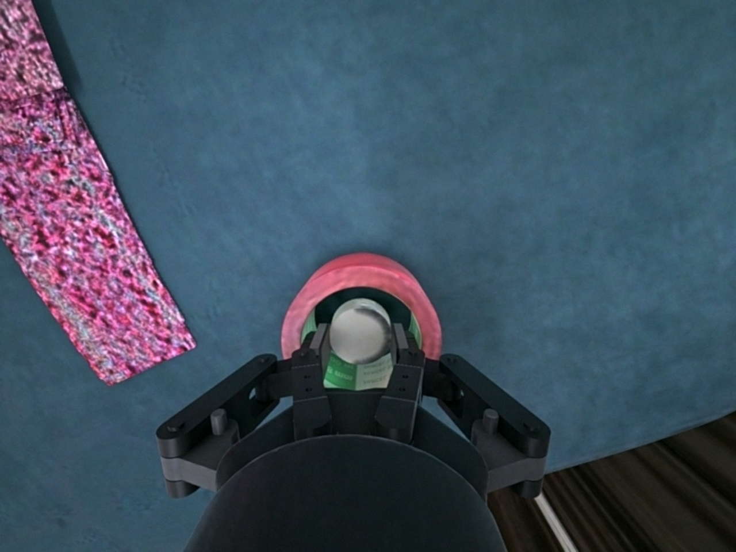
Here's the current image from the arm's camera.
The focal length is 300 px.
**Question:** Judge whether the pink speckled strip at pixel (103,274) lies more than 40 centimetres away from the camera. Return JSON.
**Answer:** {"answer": false}

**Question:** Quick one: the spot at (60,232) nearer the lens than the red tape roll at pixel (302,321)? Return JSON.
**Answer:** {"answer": false}

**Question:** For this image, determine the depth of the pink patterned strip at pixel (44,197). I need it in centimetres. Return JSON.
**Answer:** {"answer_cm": 21.1}

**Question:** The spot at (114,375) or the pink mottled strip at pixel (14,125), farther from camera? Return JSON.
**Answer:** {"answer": "spot at (114,375)"}

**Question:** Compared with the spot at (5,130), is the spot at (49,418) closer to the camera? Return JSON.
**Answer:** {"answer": false}

